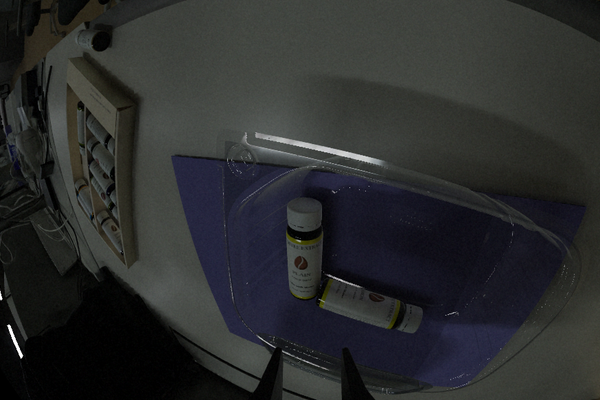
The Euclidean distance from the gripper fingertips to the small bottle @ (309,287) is 63 millimetres.
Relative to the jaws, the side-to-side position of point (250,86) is 40 millimetres to the left.
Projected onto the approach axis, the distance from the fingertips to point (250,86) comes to 67 millimetres.
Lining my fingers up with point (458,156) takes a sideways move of 81 millimetres to the right.
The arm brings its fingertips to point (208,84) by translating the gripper 75 millimetres to the left, 146 millimetres up and 78 millimetres forward.
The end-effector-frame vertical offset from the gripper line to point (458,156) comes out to 96 millimetres up.
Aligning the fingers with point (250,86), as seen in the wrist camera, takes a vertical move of 139 millimetres up.
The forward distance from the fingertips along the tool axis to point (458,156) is 34 millimetres.
